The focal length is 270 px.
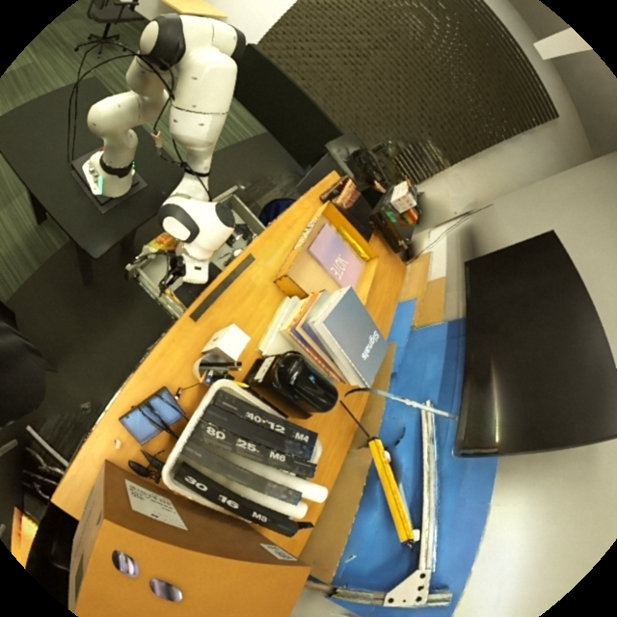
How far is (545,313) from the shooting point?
22.58 inches

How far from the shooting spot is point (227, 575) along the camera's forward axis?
0.817 feet

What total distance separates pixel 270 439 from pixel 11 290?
1644mm

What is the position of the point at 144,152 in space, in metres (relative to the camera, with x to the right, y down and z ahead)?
(-0.680, -0.644, 0.818)

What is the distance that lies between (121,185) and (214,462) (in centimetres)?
88.6

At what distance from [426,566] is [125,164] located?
143.8 cm

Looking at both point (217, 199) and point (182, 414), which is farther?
point (217, 199)

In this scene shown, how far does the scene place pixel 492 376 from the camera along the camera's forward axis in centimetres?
59.9

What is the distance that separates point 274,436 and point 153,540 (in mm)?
346

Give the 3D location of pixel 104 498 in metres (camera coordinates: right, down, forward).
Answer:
(-0.302, 0.282, 0.237)

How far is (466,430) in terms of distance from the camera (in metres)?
0.547

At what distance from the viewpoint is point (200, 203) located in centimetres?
52.7

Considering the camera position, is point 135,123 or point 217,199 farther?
point 217,199

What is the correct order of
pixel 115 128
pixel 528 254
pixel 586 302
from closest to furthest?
pixel 115 128 → pixel 586 302 → pixel 528 254

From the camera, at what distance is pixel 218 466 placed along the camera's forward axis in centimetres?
44.3

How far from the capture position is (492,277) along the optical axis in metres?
0.851

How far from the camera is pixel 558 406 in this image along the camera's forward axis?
390mm
